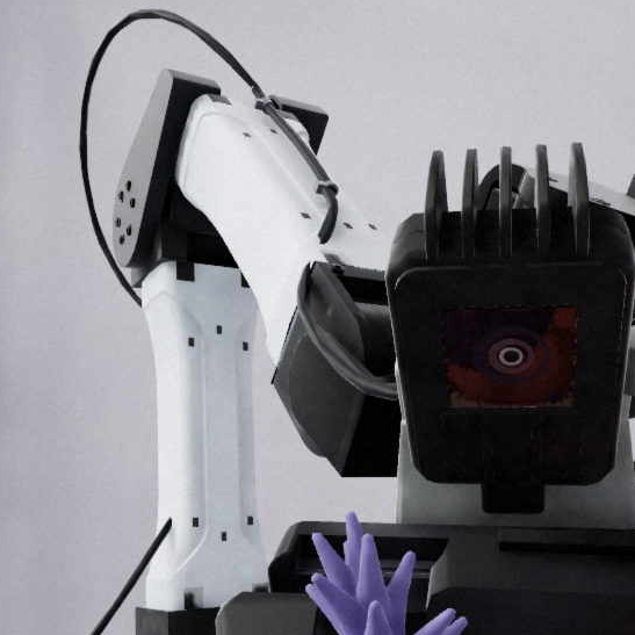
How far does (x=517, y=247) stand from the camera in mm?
113

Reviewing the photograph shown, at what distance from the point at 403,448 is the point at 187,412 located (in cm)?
31.4

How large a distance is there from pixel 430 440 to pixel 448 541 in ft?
0.13

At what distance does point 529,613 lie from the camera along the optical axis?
14.7 centimetres

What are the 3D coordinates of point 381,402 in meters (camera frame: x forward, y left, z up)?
(0.268, -0.021, -0.027)

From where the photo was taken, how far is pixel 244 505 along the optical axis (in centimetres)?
47.0

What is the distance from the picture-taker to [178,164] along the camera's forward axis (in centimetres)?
47.0

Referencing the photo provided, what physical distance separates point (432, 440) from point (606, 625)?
0.05 metres

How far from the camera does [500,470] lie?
0.14 meters

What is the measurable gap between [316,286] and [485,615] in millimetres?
181

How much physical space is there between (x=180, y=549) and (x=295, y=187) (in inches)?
8.05

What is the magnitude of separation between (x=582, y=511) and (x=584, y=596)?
26mm

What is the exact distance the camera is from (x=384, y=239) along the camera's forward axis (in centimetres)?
36.2

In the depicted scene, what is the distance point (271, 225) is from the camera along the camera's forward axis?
374 millimetres

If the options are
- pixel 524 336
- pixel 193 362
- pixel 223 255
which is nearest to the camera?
pixel 524 336

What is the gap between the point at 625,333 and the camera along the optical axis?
11.7cm

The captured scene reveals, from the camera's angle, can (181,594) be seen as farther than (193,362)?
No

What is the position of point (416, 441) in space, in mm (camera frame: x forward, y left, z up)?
(136, -16, -20)

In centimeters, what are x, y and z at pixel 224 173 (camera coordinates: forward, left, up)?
(42.7, 4.5, 6.9)

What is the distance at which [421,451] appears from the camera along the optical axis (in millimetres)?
137

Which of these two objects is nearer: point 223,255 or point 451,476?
point 451,476

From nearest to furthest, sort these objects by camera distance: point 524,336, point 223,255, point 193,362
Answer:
1. point 524,336
2. point 193,362
3. point 223,255
